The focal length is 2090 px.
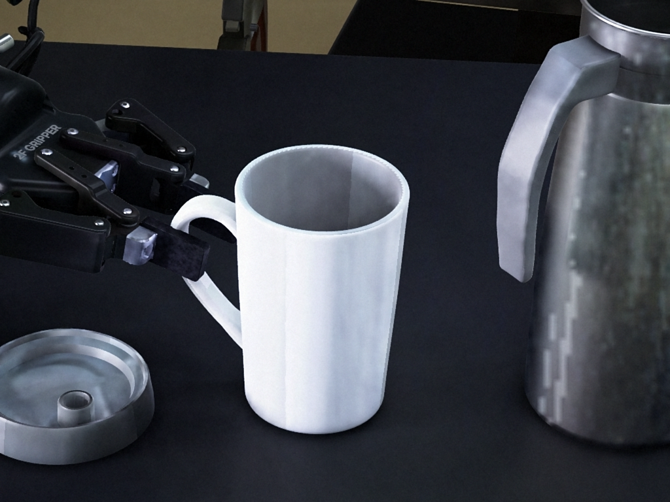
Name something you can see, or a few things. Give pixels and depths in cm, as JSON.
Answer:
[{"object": "white mug", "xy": [305, 220], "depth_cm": 107.2}, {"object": "grey round lid", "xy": [58, 386], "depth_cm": 106.7}]

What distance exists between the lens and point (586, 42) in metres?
0.960

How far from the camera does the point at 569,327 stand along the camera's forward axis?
3.381 feet

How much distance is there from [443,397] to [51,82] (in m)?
0.413

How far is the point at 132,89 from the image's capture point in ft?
4.464

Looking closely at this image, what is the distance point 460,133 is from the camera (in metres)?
1.327

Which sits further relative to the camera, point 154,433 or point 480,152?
point 480,152

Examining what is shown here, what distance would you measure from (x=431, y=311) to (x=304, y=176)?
13.7cm

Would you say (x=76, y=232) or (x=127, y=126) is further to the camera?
(x=127, y=126)

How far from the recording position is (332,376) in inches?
40.70

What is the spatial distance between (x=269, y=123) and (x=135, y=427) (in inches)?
13.23

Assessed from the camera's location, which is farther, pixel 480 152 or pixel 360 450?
pixel 480 152

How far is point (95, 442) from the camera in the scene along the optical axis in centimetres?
102.9

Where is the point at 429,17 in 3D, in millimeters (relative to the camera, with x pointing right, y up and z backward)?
(100, 246, -2203)

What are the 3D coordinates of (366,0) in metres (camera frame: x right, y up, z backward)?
(0.033, 0.268, -2.232)

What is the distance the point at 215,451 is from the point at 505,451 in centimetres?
14.5

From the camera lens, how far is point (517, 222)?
97.6cm

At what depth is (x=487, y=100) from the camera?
53.74 inches
